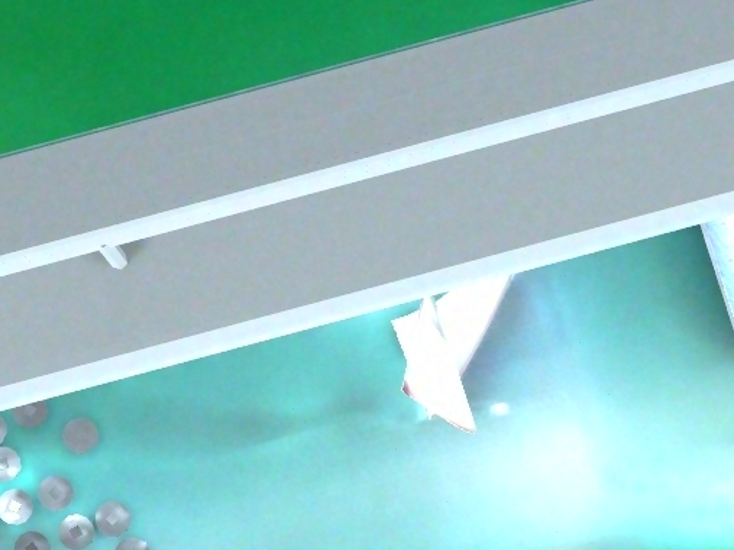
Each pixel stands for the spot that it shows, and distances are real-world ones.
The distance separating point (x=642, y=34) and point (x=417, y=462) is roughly 1.07 m.
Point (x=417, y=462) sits 1.91 m from the camera.
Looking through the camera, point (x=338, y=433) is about 1.91 m away.
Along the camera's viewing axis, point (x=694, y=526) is 1.90 m out.
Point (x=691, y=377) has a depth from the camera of 1.91 m.
